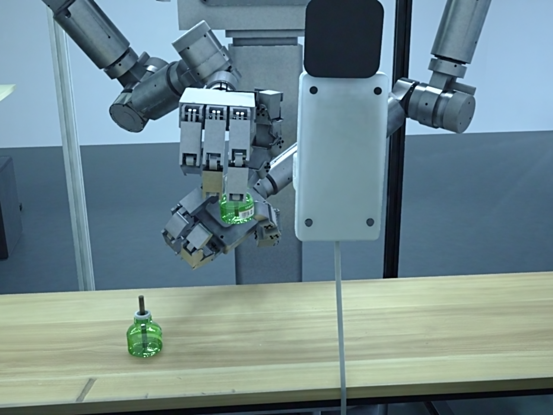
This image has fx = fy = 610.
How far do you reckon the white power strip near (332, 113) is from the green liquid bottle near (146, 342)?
About 385 millimeters, straight-line.
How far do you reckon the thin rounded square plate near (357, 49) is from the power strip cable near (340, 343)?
About 328 millimeters, straight-line.
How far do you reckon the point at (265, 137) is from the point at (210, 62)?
About 205 millimeters, straight-line.
